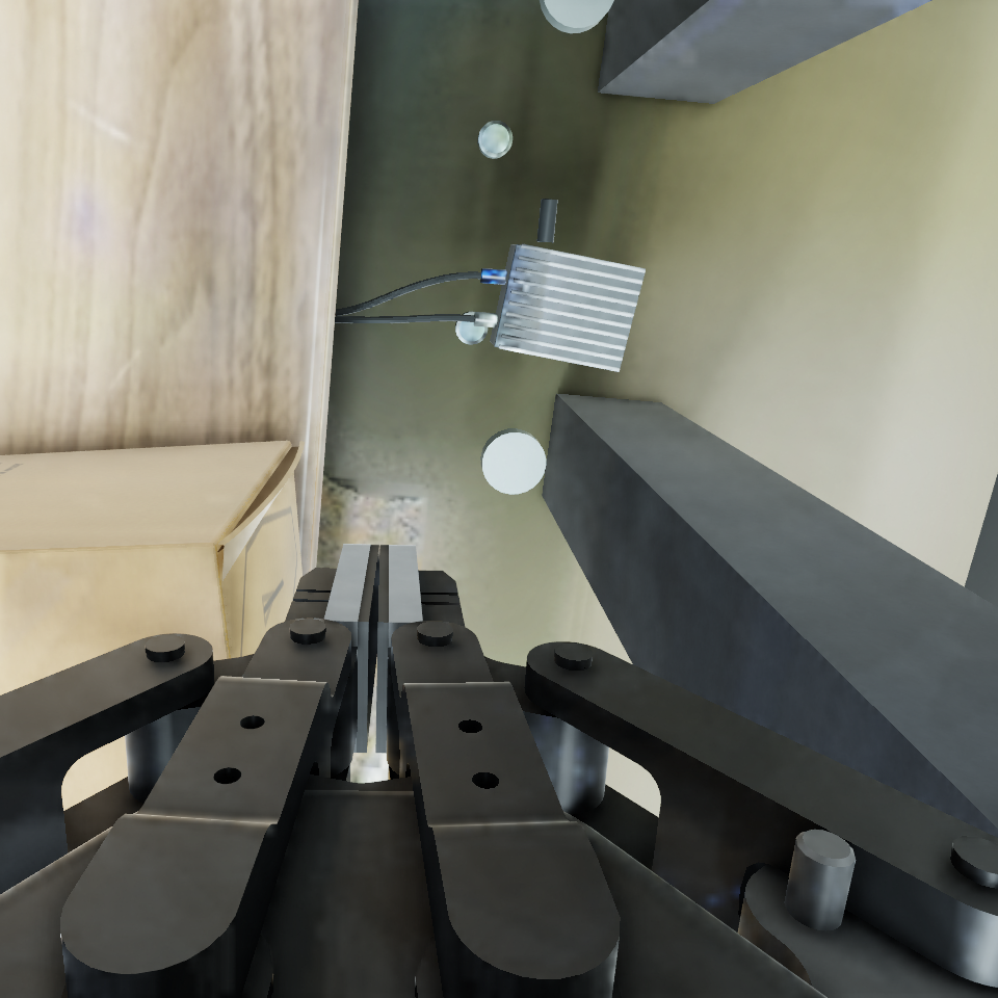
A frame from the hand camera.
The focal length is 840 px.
So is pixel (944, 786) left of the fingers, or right of them?
A) left B) right
B
How far forward along the gripper's pointing direction does pixel (944, 786) sit relative to the gripper's fingertips?
A) 11.4 cm B) 5.6 cm C) 1.4 cm D) 2.8 cm
A
